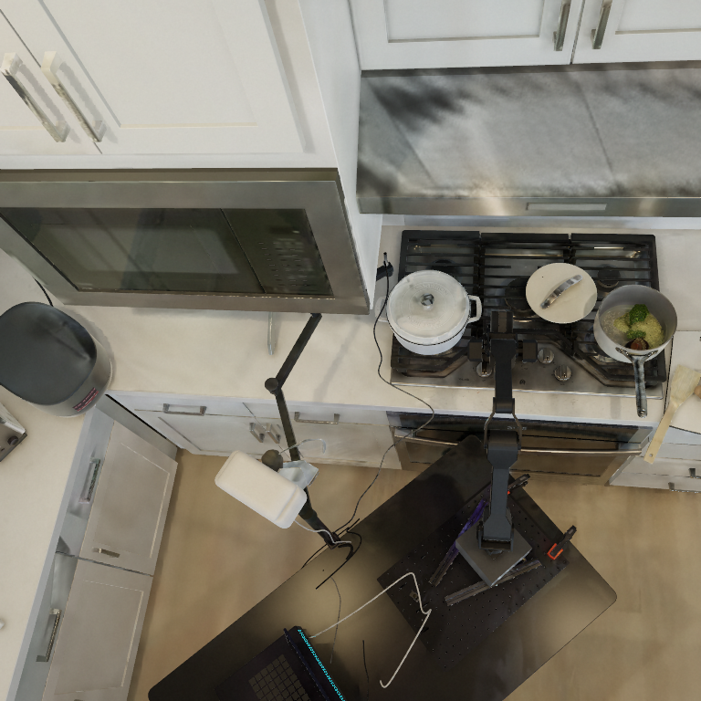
The estimated depth of the point at [631, 591] from the camera is 2.5 metres.
The z-distance from the camera to the white cutting board located at [685, 352] is 1.9 metres.
The point at [644, 562] lies at roughly 2.5 metres from the camera.
From the viewpoint of this photo, the rice cooker located at [70, 374] is 2.0 metres away.
